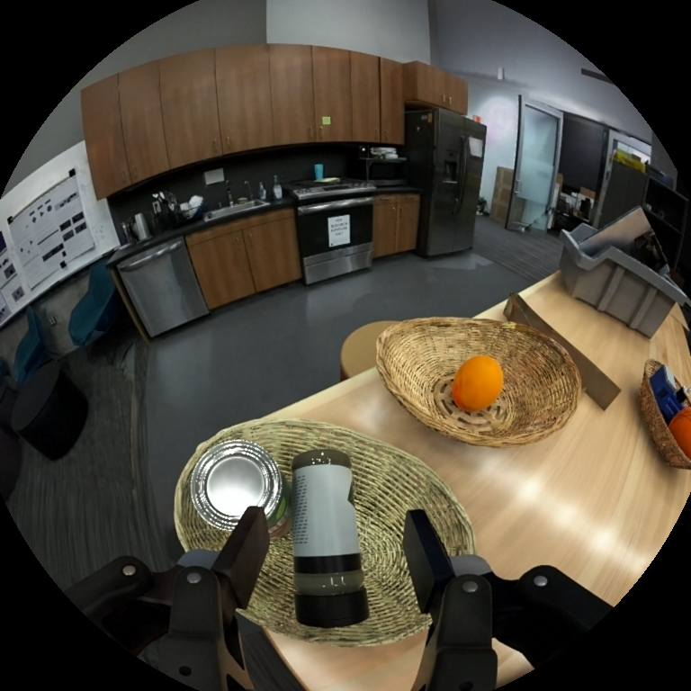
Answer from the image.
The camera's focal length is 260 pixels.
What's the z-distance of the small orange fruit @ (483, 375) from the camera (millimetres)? Roughly 234mm
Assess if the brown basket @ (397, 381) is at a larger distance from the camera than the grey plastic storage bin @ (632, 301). No
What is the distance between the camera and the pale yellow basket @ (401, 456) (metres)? Roughly 0.186m
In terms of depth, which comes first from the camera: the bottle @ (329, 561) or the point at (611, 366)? The bottle @ (329, 561)
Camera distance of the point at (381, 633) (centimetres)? Roughly 9.2cm
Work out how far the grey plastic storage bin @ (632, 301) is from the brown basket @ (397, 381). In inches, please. Roughly 26.3in
